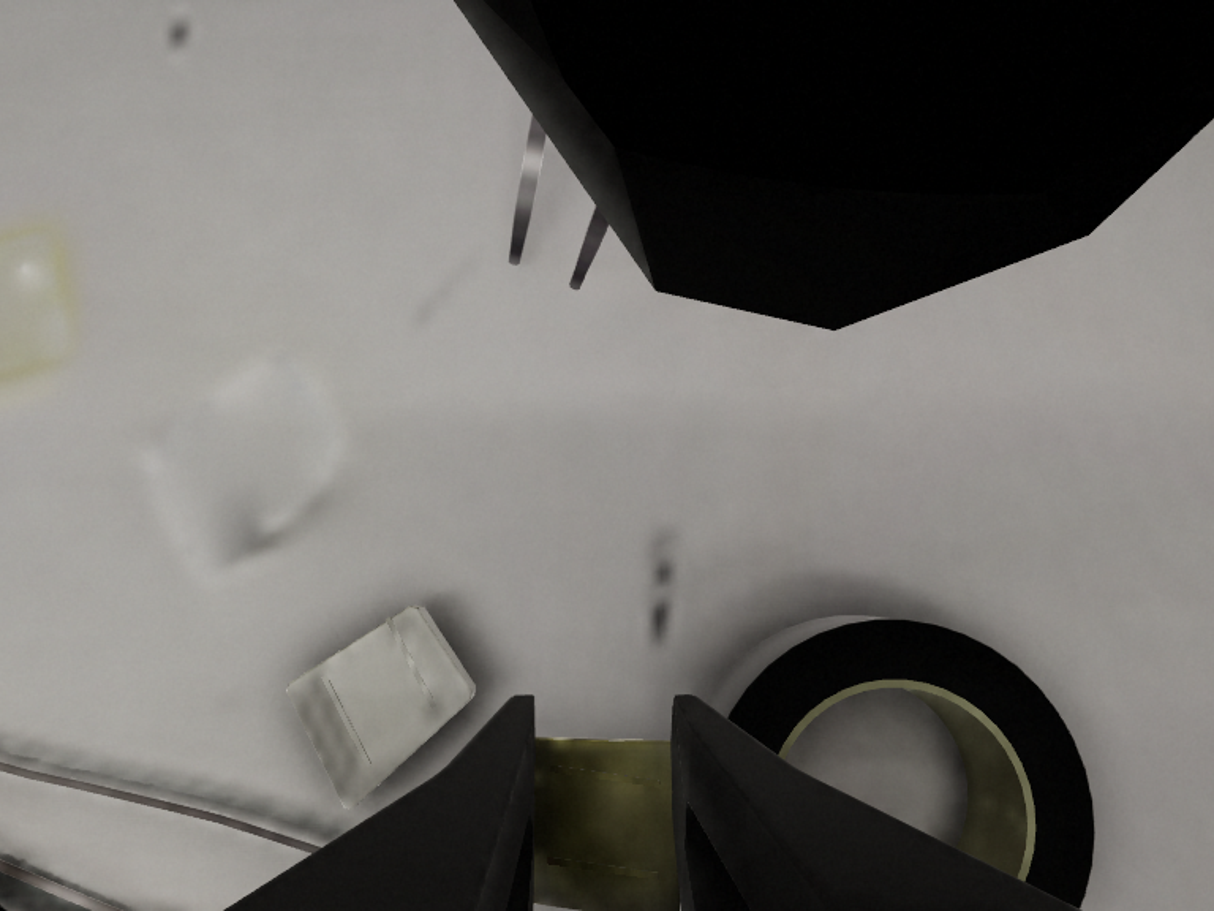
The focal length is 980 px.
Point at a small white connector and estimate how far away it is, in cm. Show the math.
Position in the image: (356, 747)
Opposite edges: (315, 749), (456, 655)
Span in the image = sqrt((456 - 315)^2 + (749 - 655)^2) = 169 px
Real span ≈ 2.7 cm
Depth = focal length * real span / span in the image = 980 * 2.7 / 169 = 15.7 cm
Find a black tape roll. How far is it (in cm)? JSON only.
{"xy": [1014, 818], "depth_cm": 14.7}
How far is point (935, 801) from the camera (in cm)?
16.4
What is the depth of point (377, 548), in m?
0.170
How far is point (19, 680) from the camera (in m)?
0.166
